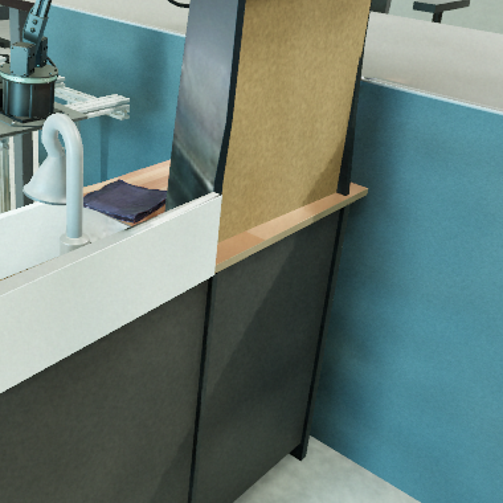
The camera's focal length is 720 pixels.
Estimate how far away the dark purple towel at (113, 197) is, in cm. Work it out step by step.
Real size ≈ 10.8 cm
Endpoints: (90, 192), (157, 209)
Apparent size = √((157 - 90)² + (209 - 192)²) = 69 px
Depth = focal length × real size / apparent size = 720 × 10.8 / 69 = 112.7 cm
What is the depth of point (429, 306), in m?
1.16
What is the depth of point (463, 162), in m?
1.06
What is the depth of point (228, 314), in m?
0.98
